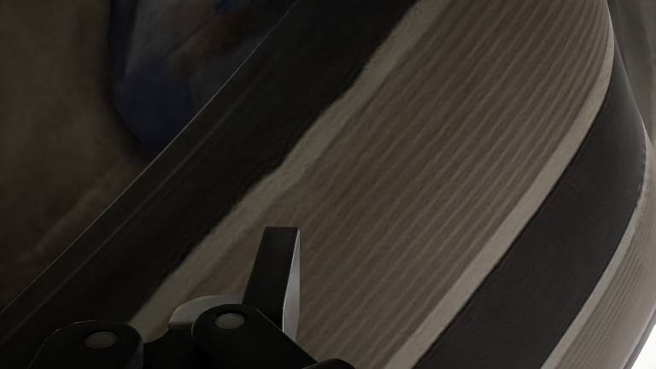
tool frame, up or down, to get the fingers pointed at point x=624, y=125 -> To aim directly at point x=624, y=125, the end effector must shift, in its own frame, down.
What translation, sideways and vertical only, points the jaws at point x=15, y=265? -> To point right at point x=15, y=265, I need to shift 19.8 centimetres to the left and 9.4 centimetres down.
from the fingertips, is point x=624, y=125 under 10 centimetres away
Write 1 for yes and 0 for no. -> 0
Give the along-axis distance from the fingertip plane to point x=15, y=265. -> Point x=15, y=265 lies ahead of the gripper tips, along the gripper axis, by 17.7 centimetres.
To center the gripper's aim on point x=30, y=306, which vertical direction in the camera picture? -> To point right at point x=30, y=306, the image-frame shift for the gripper is down.
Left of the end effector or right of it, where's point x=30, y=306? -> In the photo, point x=30, y=306 is found to the left of the gripper.
